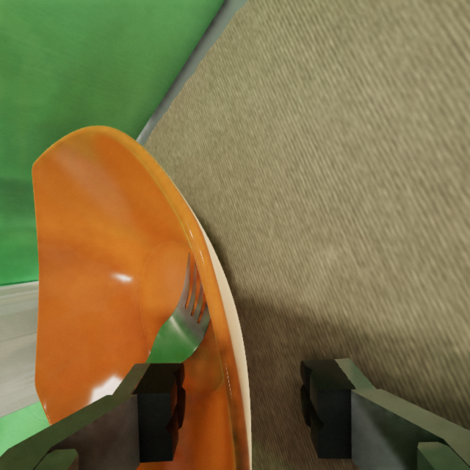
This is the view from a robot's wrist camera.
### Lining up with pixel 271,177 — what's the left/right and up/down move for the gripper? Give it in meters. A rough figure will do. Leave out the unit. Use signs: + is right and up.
[0.01, 0.07]

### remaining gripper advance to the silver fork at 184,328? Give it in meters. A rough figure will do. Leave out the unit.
0.07

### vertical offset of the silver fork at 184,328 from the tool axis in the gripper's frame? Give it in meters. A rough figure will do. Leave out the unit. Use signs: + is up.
-0.01

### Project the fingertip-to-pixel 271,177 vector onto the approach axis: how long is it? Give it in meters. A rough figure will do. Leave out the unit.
0.03

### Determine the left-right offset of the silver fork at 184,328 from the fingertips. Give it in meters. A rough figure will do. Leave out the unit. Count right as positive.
-0.03

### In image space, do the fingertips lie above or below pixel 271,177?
below

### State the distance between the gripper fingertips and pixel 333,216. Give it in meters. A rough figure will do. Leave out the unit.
0.06

